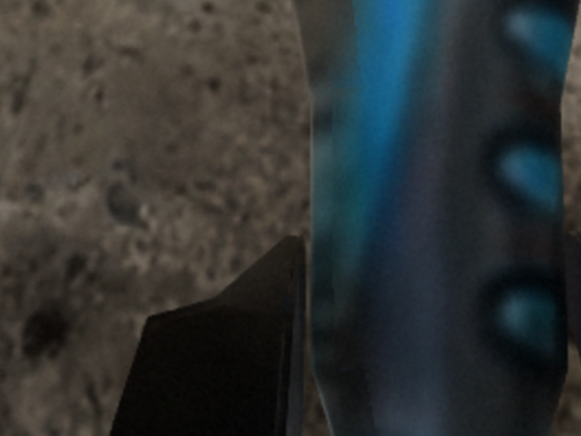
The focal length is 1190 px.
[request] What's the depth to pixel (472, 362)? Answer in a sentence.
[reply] Pixel (472, 362) is at a depth of 0.11 meters.
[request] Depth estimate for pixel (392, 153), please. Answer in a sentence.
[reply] In camera coordinates, pixel (392, 153) has a depth of 0.11 meters.
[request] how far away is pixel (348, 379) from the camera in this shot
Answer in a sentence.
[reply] Relative to the camera, pixel (348, 379) sits at a depth of 0.11 meters.
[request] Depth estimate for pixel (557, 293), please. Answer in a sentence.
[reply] The z-distance from the camera to pixel (557, 293) is 0.12 meters.
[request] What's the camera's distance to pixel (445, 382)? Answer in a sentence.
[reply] Pixel (445, 382) has a depth from the camera of 0.11 meters.
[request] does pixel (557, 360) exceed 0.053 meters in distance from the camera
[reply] yes
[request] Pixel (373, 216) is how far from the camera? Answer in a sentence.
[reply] Pixel (373, 216) has a depth from the camera of 0.11 meters.
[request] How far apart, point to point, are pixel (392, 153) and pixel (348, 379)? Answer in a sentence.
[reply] Pixel (348, 379) lies at a distance from pixel (392, 153) of about 0.02 meters.
